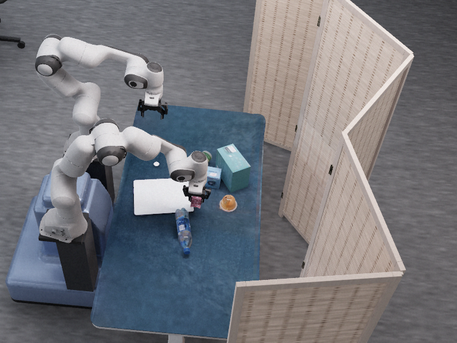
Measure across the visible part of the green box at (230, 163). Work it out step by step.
Actual size ≈ 24.4 cm
Edge pixels: (220, 147), (245, 187)
Apparent size = √((245 - 220)² + (187 - 147)²) = 47 px
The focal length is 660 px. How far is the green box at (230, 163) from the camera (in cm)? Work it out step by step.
Distance = focal length × actual size / apparent size = 660 × 24.4 / 47 = 342.6 cm
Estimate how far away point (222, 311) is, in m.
2.94
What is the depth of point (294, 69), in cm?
399.4
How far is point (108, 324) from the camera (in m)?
2.86
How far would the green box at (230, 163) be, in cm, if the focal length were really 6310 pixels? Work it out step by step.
Distance = focal length × actual size / apparent size = 6310 × 24.4 / 47 = 3275.8 cm
